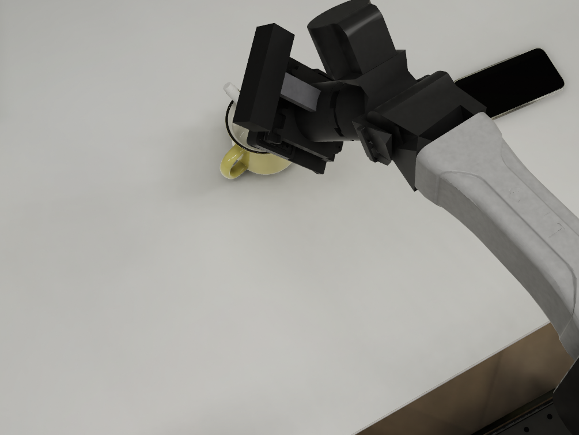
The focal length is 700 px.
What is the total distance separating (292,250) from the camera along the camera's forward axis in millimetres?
910

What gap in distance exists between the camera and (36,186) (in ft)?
3.080

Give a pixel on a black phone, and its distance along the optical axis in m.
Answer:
(538, 82), 0.980 m

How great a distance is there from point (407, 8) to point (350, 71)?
19.58 inches

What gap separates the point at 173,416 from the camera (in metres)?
0.841

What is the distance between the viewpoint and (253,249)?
91.0 cm

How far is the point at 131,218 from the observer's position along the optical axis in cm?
92.4

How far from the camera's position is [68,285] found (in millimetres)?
894

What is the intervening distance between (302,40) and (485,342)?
48.9 centimetres

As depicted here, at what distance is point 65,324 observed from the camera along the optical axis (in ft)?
2.880

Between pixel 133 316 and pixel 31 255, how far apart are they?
0.159 m

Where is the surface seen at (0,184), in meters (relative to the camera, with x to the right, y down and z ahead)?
(-0.387, -0.044, 0.940)

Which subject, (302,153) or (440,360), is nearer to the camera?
(302,153)

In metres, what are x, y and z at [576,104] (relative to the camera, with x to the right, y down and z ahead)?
(0.401, -0.158, 0.980)

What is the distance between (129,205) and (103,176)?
0.186ft

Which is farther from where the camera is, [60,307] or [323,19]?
[60,307]

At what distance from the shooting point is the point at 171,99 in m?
0.982

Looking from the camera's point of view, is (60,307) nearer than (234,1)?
Yes
